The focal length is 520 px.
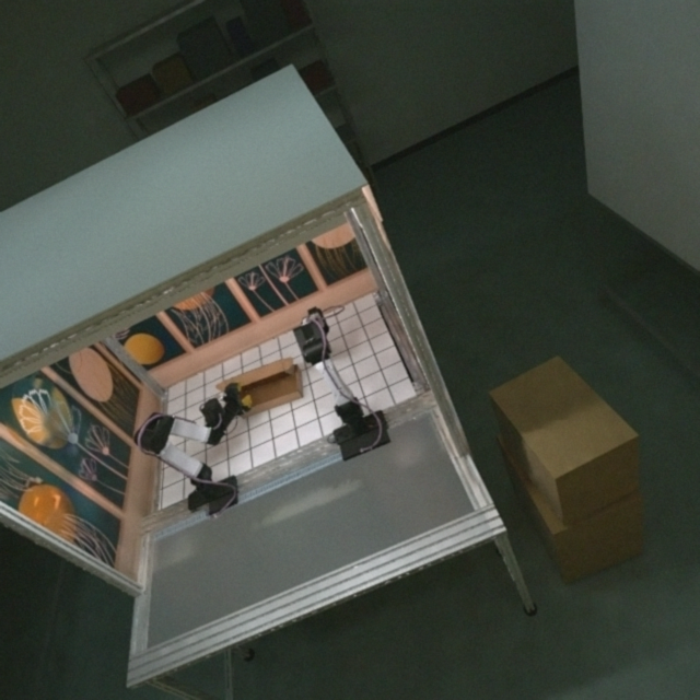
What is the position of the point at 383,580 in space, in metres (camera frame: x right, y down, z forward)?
(0.097, 0.670, 1.518)

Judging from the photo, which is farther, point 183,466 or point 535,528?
point 535,528

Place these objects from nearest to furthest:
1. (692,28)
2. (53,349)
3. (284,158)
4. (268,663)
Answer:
(53,349) < (284,158) < (692,28) < (268,663)

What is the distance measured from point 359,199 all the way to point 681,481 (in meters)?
1.927

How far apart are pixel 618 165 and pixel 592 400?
1049mm

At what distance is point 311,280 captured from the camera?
2403 mm

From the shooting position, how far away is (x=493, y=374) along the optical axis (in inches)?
112.96

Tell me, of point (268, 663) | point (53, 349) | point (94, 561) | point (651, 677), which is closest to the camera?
point (53, 349)

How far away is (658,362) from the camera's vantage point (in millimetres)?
2547

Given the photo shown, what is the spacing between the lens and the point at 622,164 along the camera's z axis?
2069mm

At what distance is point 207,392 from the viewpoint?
241.9 cm

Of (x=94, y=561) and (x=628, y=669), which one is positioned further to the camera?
(x=628, y=669)

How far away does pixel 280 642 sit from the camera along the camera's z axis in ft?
7.550

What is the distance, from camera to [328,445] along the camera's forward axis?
6.382 ft

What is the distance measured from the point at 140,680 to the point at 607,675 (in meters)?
1.548

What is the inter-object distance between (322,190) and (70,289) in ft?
2.053

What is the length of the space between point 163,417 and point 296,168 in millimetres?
967

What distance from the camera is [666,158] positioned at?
5.902 feet

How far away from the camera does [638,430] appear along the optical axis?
2.355 metres

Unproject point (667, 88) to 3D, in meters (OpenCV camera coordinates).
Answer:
(1.003, -0.827, 1.647)

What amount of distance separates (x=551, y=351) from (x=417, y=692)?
176.0cm

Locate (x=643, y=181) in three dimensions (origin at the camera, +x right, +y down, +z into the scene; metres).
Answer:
(1.117, -0.643, 1.984)

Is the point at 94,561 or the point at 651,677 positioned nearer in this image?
the point at 94,561
